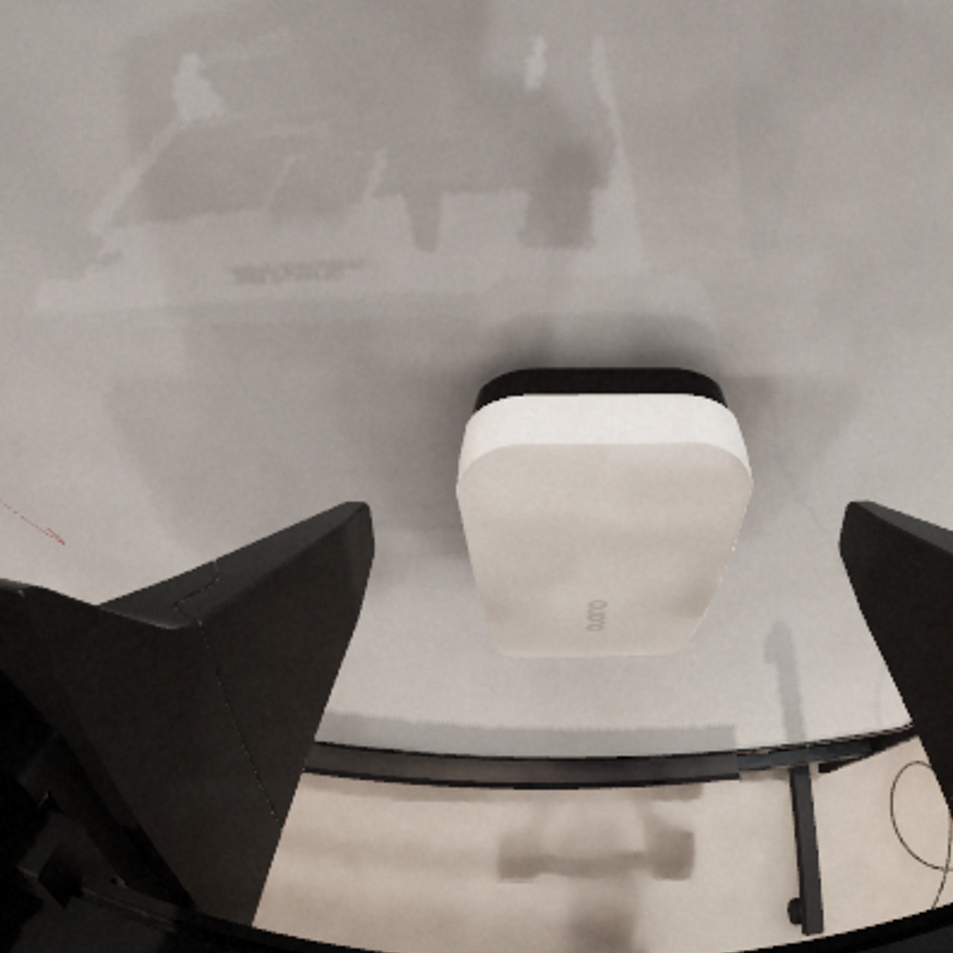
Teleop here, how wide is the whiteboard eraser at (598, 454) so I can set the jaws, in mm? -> Approximately 59 mm.
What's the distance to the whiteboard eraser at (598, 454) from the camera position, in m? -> It's roughly 0.119 m from the lens.
